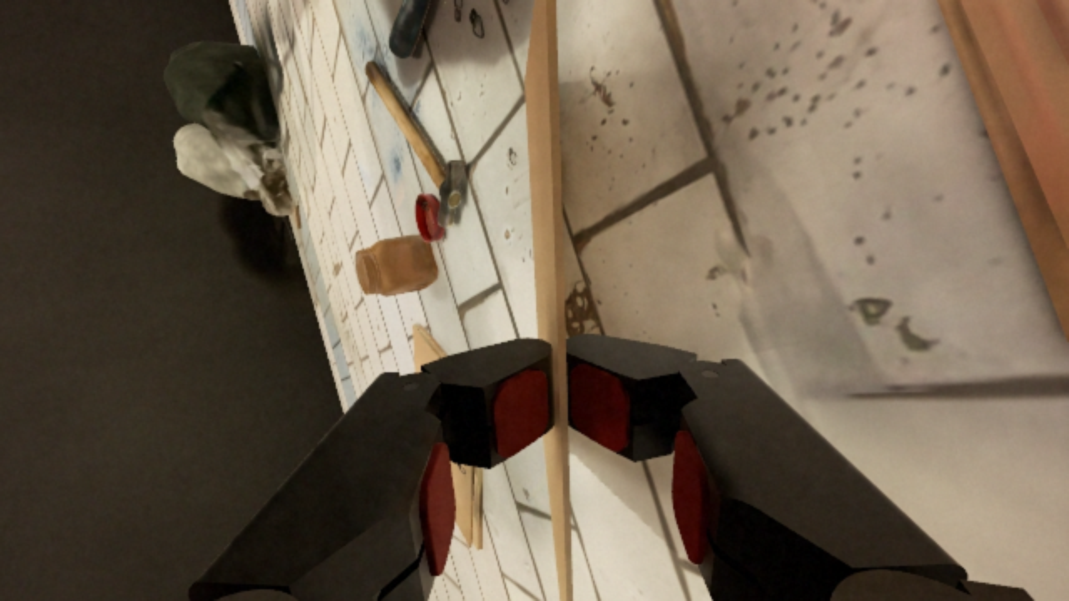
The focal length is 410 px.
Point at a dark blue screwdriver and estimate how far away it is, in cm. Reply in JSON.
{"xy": [410, 19], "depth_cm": 43.8}
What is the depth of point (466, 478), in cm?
63.7
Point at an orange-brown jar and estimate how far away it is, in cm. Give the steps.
Location: (416, 264)
Edges: (355, 273), (434, 258)
Apparent span = sqrt((434 - 355)^2 + (273 - 258)^2) = 80 px
True span ≈ 11.4 cm
Depth = focal length * true span / apparent span = 410 * 11.4 / 80 = 58.4 cm
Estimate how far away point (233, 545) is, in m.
0.09
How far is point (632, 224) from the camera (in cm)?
28.4
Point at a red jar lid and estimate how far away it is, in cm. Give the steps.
Location: (426, 227)
Edges: (424, 193), (433, 241)
Apparent span = sqrt((433 - 424)^2 + (241 - 193)^2) = 49 px
True span ≈ 6.4 cm
Depth = focal length * true span / apparent span = 410 * 6.4 / 49 = 53.6 cm
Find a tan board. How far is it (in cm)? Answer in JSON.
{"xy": [557, 267], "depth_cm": 14.4}
